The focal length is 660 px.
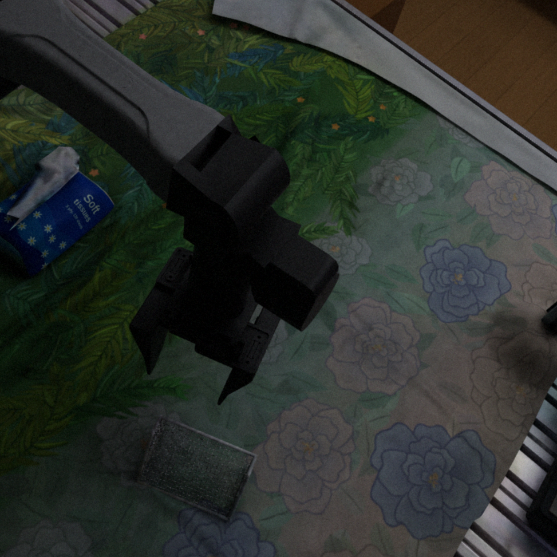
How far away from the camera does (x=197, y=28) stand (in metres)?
1.052

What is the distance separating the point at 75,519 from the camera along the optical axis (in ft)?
2.281

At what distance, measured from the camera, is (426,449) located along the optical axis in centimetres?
78.7

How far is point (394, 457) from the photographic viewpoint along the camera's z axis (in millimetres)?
777

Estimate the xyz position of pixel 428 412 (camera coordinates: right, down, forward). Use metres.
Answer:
(0.184, 0.165, 0.809)

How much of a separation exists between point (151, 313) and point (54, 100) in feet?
0.694

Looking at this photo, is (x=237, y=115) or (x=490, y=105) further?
(x=490, y=105)

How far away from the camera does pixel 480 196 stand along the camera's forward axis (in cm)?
98.1

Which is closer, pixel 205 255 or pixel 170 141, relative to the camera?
pixel 170 141

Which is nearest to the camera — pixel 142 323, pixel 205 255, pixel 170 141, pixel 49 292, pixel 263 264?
pixel 170 141

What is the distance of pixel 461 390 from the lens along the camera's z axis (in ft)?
2.720

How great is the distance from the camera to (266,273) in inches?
20.25

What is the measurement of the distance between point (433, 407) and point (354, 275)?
19.9 centimetres

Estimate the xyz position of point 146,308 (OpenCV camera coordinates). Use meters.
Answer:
(-0.124, 0.028, 0.623)

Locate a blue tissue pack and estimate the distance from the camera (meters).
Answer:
[36, 205], 0.801 meters

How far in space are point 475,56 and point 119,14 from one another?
1.560 m

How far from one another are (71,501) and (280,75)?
2.238 ft

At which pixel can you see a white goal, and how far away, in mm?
(157, 434), 731 mm

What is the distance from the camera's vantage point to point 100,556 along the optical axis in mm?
683
